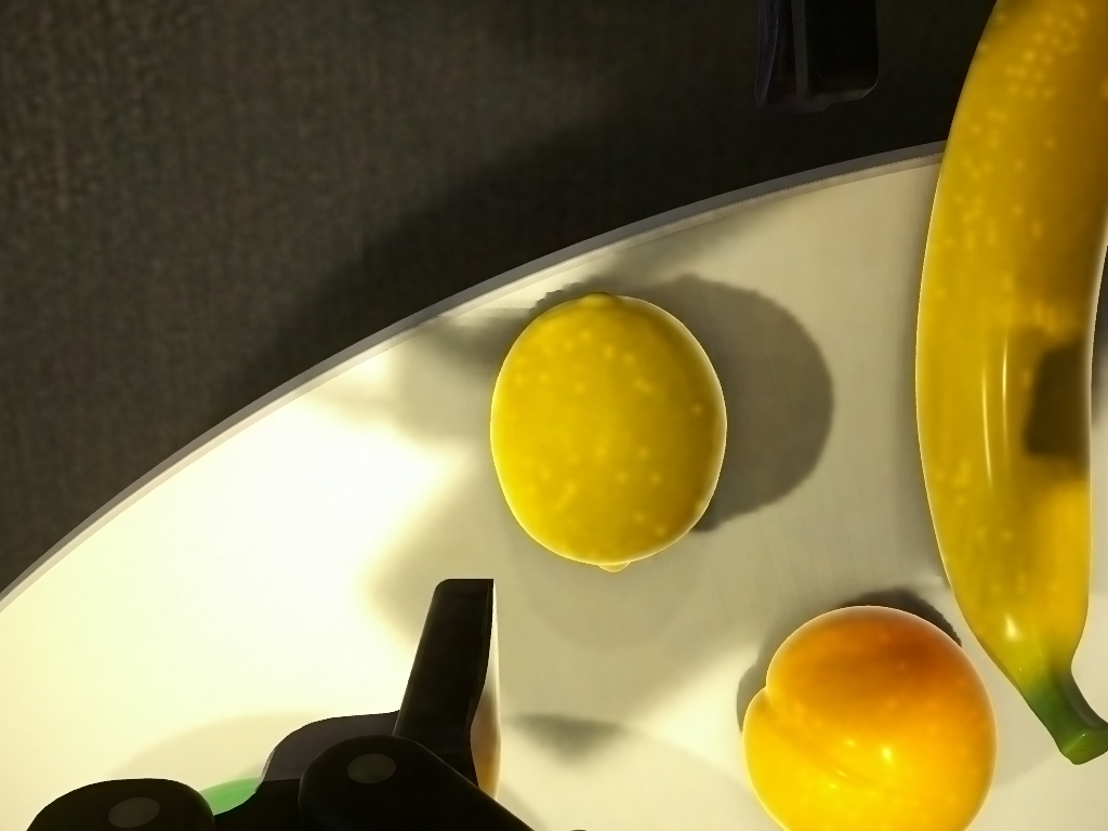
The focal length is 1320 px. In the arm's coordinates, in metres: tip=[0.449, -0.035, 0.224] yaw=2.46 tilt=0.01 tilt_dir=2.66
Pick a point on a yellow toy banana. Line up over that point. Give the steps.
Yellow toy banana: pixel (1014, 205)
Where the gripper would land: (717, 305)
Offset right in the picture ≈ 0.058 m
Offset up in the picture ≈ 0.029 m
Picture right, in the arm's axes = (cos(yaw), sin(yaw)) = (cos(2.46), sin(2.46)) = (-0.777, 0.630)
Picture up, in the arm's axes = (-sin(yaw), cos(yaw)) = (-0.630, -0.777)
Move = offset right * picture right + offset up * picture up = 0.058 * (-0.777, 0.630) + 0.029 * (-0.630, -0.777) = (-0.063, 0.014) m
Target = tip + move = (0.449, -0.035) + (-0.063, 0.014) = (0.386, -0.021) m
Length of the move = sqrt((-0.063)^2 + 0.014^2) = 0.065 m
Lined up already (within 0.02 m)? 0.065 >= 0.02, so no
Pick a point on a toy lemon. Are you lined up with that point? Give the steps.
Toy lemon: pixel (584, 420)
Where the gripper would land: (717, 305)
Offset right in the picture ≈ -0.032 m
Offset up in the picture ≈ -0.012 m
Picture right, in the arm's axes = (cos(yaw), sin(yaw)) = (cos(2.46), sin(2.46)) = (-0.777, 0.630)
Picture up, in the arm's axes = (-sin(yaw), cos(yaw)) = (-0.630, -0.777)
Move = offset right * picture right + offset up * picture up = -0.032 * (-0.777, 0.630) + (-0.012) * (-0.630, -0.777) = (0.032, -0.011) m
Target = tip + move = (0.449, -0.035) + (0.032, -0.011) = (0.481, -0.046) m
Length of the move = sqrt(0.032^2 + (-0.011)^2) = 0.034 m
Lined up (within 0.02 m)? 0.034 >= 0.02, so no
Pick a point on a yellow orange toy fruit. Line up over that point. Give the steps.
Yellow orange toy fruit: pixel (857, 722)
Where the gripper would land: (717, 305)
Offset right in the picture ≈ 0.028 m
Offset up in the picture ≈ -0.085 m
Picture right, in the arm's axes = (cos(yaw), sin(yaw)) = (cos(2.46), sin(2.46)) = (-0.777, 0.630)
Picture up, in the arm's axes = (-sin(yaw), cos(yaw)) = (-0.630, -0.777)
Move = offset right * picture right + offset up * picture up = 0.028 * (-0.777, 0.630) + (-0.085) * (-0.630, -0.777) = (0.032, 0.084) m
Target = tip + move = (0.449, -0.035) + (0.032, 0.084) = (0.481, 0.049) m
Length of the move = sqrt(0.032^2 + 0.084^2) = 0.090 m
Lined up already (within 0.02 m)? 0.090 >= 0.02, so no
